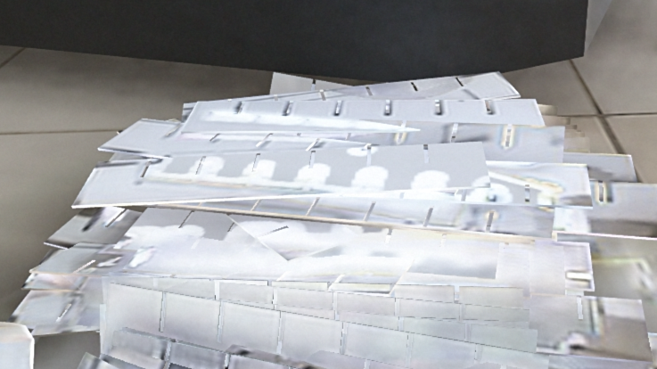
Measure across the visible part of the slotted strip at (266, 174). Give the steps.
Actual size ≈ 13.8 cm
Endpoints: (84, 184), (486, 164)
Apparent size = sqrt((486 - 84)^2 + (184 - 164)^2) = 402 px
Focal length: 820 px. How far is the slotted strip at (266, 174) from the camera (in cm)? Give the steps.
Depth = focal length * actual size / apparent size = 820 * 13.8 / 402 = 28.1 cm
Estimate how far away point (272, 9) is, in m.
0.42
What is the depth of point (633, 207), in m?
0.28
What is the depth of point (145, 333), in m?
0.25
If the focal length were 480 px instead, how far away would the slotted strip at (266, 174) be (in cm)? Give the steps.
Depth = focal length * actual size / apparent size = 480 * 13.8 / 402 = 16.5 cm
